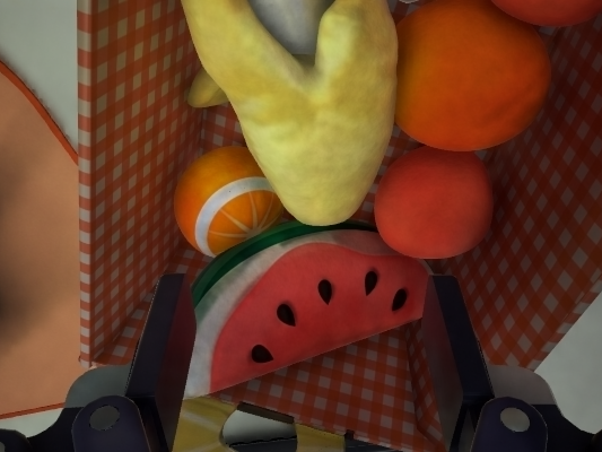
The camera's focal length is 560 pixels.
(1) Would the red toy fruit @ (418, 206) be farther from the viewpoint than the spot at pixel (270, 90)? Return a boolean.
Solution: true
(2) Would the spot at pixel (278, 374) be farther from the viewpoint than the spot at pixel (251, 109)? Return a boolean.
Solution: true
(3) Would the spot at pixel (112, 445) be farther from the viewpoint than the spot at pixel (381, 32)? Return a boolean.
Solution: false
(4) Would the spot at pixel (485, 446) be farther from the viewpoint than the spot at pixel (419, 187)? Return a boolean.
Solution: false
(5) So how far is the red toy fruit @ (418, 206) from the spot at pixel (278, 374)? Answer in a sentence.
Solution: A string stretched from the red toy fruit @ (418, 206) to the spot at pixel (278, 374) would measure 10.4 centimetres.
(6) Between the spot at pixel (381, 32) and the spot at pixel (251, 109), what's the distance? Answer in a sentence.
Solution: The direct distance between the spot at pixel (381, 32) and the spot at pixel (251, 109) works out to 5.1 centimetres.
